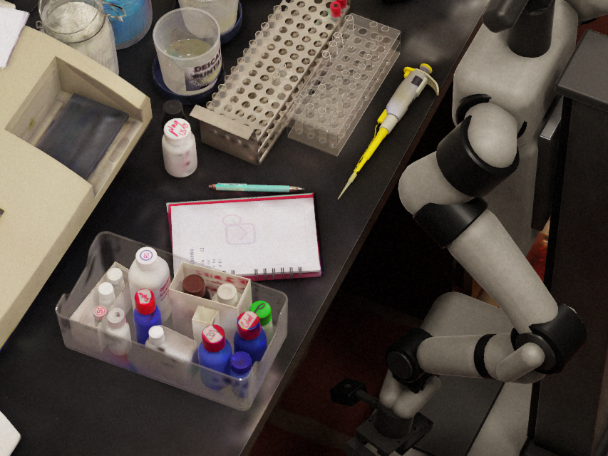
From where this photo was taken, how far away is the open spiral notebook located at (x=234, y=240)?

Around 11.1 ft.

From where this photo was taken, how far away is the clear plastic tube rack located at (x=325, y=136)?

Around 11.3 ft.

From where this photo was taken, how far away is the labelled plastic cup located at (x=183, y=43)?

Around 11.7 ft.

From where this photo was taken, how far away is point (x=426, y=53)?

Around 11.7 ft.

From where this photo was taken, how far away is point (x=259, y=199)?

Around 11.3 ft.

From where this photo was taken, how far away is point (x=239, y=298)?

Around 10.6 ft.

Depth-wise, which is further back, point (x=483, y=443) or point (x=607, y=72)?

Point (x=483, y=443).

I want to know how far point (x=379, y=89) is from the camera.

Around 11.6 ft.

